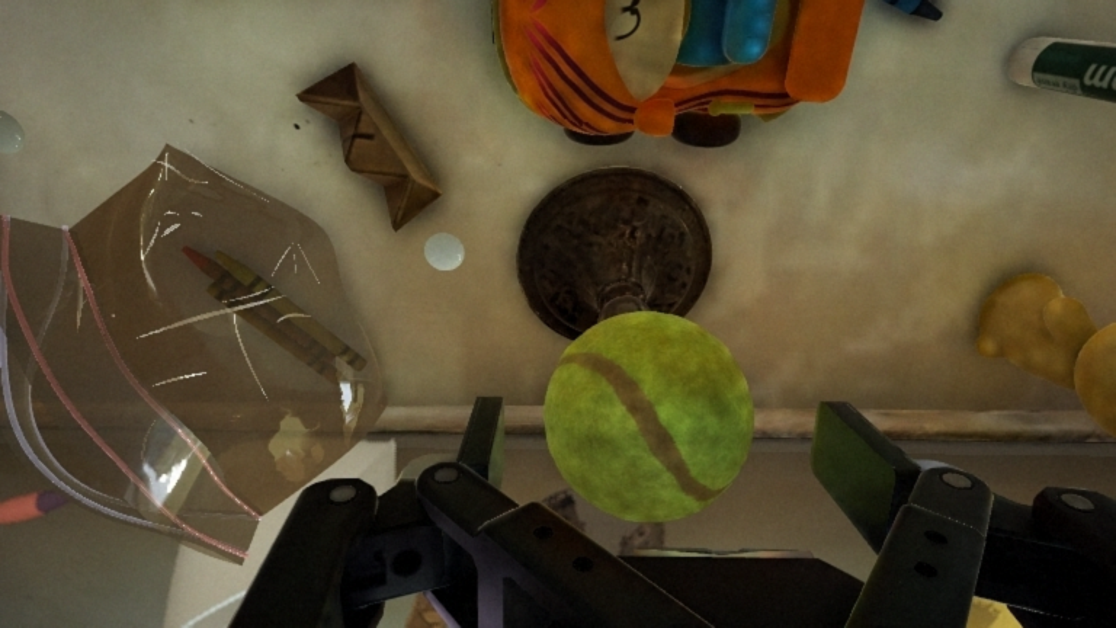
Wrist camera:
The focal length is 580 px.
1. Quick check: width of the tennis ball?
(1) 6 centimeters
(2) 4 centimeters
(1)
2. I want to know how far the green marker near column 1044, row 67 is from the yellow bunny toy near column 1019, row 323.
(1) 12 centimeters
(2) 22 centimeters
(1)
